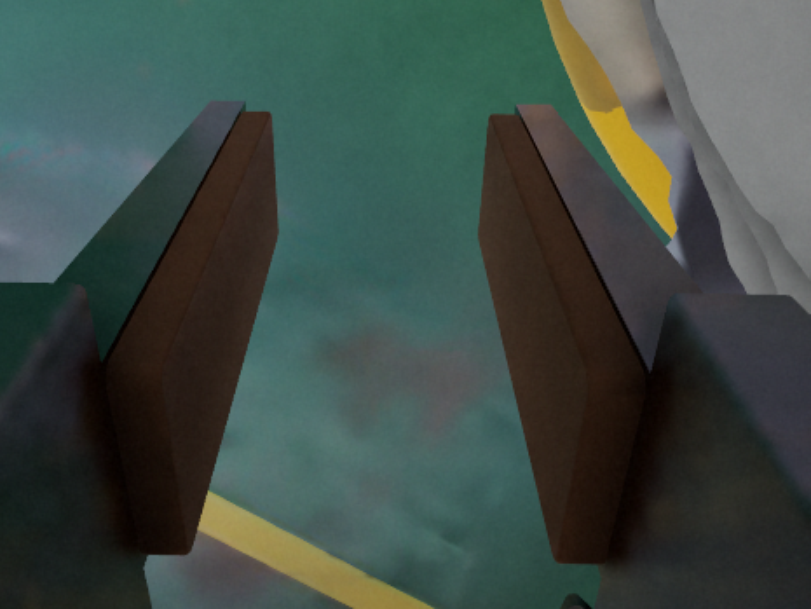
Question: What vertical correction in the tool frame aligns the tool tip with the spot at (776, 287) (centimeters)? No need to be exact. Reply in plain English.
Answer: Should be 5 cm down.

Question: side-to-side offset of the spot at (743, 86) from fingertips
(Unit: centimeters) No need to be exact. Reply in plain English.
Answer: I'd say 6 cm right.

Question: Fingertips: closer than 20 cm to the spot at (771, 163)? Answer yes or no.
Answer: Yes

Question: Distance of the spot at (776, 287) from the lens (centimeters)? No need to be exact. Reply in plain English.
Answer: I'd say 15 cm.

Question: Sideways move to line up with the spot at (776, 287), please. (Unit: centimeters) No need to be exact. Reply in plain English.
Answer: Close to 8 cm right.

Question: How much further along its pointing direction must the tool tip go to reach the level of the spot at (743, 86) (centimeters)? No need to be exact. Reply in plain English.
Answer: 4 cm from the fingertips.

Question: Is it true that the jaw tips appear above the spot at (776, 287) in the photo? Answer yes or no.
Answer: Yes.

